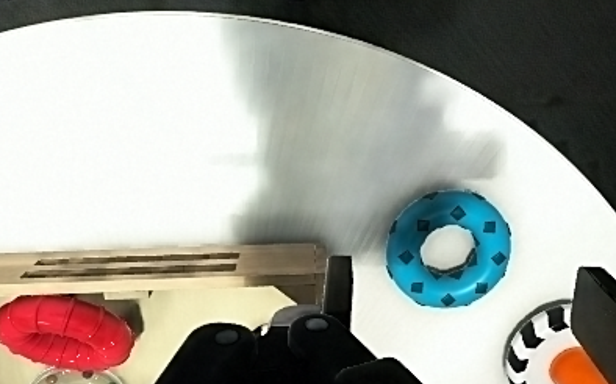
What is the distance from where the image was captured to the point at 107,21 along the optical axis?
1.231 ft

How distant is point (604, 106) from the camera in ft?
4.80

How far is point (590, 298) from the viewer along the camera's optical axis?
145mm

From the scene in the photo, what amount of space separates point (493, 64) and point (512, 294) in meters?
1.12

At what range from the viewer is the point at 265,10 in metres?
1.38

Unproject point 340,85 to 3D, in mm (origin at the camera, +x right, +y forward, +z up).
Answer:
(24, 389, 78)

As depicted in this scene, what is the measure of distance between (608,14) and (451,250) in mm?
1289

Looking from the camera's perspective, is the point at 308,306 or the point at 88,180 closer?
the point at 308,306

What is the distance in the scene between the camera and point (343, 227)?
424 mm

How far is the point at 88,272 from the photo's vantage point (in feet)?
1.31

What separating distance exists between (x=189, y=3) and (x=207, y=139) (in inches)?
42.84

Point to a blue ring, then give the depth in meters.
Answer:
(408, 269), 0.403 meters

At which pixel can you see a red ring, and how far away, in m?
(66,322), 0.372 m

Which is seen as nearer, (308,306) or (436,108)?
(308,306)

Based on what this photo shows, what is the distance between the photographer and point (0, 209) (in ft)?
1.38

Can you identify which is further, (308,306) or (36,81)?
(36,81)

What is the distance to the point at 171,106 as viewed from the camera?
0.39 metres

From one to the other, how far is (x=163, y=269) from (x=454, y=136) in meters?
0.23

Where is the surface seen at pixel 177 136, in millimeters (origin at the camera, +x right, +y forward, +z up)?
(-94, 401, 41)
